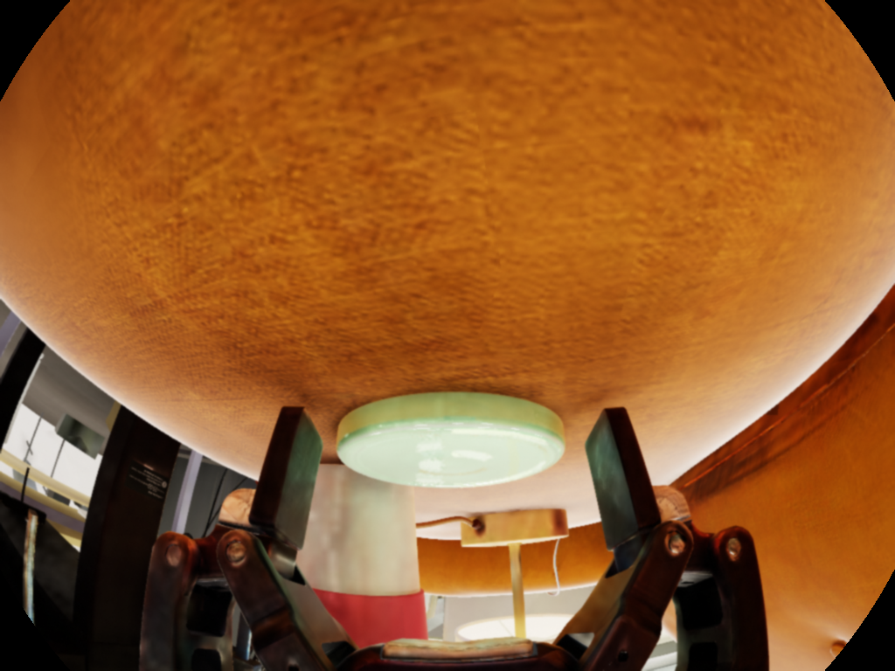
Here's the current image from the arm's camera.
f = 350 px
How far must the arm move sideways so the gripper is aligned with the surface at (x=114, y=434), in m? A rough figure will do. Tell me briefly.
From here, 0.38 m to the left.
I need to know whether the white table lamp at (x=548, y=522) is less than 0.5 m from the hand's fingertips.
Yes.
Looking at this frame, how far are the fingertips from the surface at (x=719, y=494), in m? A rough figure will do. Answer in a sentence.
The fingertips are 0.32 m from the surface at (x=719, y=494).
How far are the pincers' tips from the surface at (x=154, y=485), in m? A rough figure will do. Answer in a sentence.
I estimate 0.40 m.
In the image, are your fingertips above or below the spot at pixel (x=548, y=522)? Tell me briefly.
In the image, the fingertips are above the spot at pixel (x=548, y=522).
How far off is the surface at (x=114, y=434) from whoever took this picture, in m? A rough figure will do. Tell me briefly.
Roughly 0.25 m.
